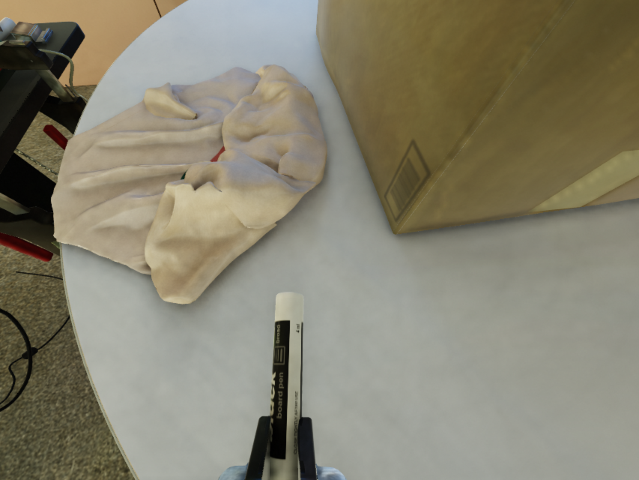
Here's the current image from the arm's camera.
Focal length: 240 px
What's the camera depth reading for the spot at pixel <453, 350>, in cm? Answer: 22.1 cm
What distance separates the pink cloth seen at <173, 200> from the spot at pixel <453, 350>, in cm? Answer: 29.5 cm
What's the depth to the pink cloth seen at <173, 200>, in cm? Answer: 22.1 cm
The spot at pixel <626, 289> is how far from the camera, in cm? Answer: 26.5 cm
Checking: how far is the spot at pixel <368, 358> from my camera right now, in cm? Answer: 21.1 cm
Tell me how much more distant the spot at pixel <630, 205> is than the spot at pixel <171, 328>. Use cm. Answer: 11.3 cm
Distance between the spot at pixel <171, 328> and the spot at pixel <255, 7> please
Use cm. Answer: 67.5 cm
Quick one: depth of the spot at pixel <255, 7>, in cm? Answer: 51.5 cm
